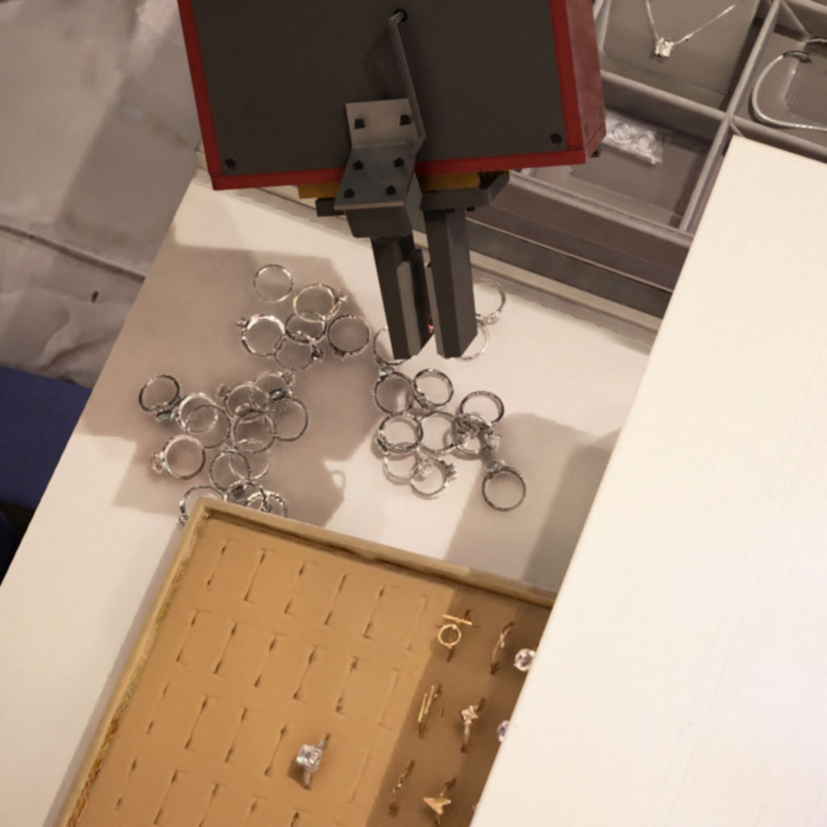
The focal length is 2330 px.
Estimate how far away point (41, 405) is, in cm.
185.7
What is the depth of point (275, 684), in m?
0.994
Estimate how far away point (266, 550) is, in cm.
102.1
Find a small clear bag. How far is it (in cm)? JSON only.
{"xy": [619, 136], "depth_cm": 105.9}
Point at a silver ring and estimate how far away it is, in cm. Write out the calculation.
Position in the image: (159, 464)
Edge pixels: (166, 441), (193, 477)
Size in the image = √((193 − 166)² + (477 − 441)²) = 45 px
Physical size ≈ 2.1 cm
Depth = focal length × physical size / size in the image = 2330 × 2.1 / 45 = 108.7 cm
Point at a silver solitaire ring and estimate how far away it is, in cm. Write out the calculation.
Position in the image: (337, 295)
Edge pixels: (293, 302), (347, 302)
Size in the image = 347 − 293 = 54 px
Physical size ≈ 2.5 cm
Depth = focal length × physical size / size in the image = 2330 × 2.5 / 54 = 107.9 cm
